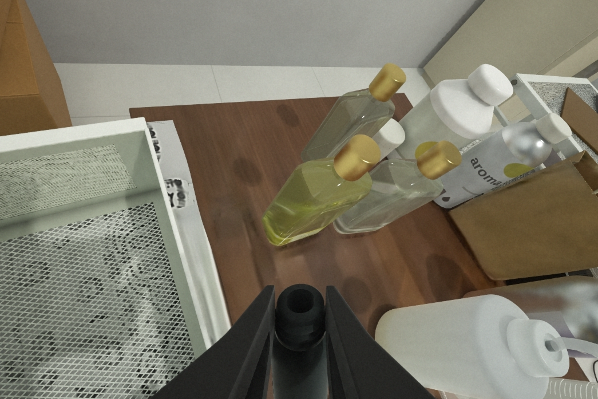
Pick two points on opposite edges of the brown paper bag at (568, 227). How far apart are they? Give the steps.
Real span ≈ 14.1 cm
Edge pixels: (558, 162), (576, 270)
Span in the image = √((576 − 558)² + (270 − 162)²) = 109 px
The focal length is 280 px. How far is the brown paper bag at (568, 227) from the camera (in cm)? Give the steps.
Distance from the camera = focal length × real span / span in the image = 280 × 14.1 / 109 = 36.2 cm
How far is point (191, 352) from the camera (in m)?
0.24
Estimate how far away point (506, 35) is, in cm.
112.8
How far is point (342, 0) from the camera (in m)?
0.93
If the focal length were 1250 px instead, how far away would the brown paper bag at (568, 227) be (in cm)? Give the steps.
Distance from the camera = focal length × real span / span in the image = 1250 × 14.1 / 109 = 161.7 cm
